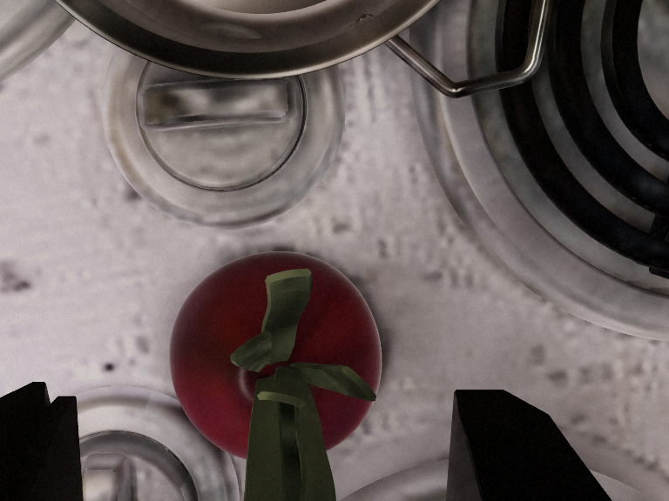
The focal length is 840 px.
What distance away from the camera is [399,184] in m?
0.19

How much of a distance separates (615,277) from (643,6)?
0.06 meters

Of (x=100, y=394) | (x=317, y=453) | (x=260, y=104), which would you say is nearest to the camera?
(x=317, y=453)

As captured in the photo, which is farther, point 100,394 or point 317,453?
point 100,394

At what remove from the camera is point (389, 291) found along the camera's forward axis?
0.20 metres

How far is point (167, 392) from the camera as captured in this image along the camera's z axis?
0.20 m

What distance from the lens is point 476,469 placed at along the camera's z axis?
10.3 cm

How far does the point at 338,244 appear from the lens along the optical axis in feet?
0.64

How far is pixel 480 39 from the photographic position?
18.5 centimetres

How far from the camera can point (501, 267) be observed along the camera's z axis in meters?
0.20

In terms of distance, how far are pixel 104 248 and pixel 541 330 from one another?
0.10m

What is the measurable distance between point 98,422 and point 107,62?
3.24 inches

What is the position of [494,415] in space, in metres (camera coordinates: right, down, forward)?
(0.022, 0.022, 0.115)

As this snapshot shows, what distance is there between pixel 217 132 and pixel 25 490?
9.8 cm

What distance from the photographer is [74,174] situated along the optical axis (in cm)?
19.0

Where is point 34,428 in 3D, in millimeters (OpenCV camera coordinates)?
(-39, 23, 108)
